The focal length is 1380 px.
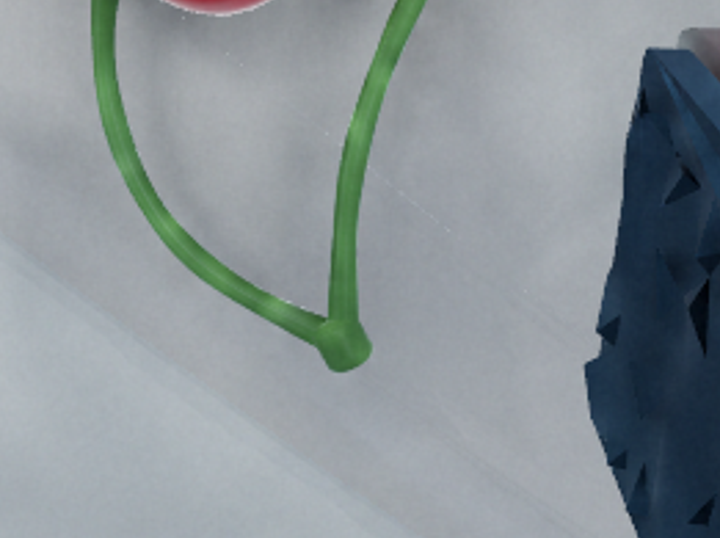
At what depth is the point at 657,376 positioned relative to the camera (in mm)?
68

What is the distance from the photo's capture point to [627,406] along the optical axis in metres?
0.072

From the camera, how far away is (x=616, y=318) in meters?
0.075

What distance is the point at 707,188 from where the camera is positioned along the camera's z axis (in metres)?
0.061

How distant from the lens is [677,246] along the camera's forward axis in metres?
0.066

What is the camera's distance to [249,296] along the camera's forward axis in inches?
3.89

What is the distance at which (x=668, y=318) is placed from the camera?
6.6 centimetres

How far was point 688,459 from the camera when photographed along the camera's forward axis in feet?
0.205
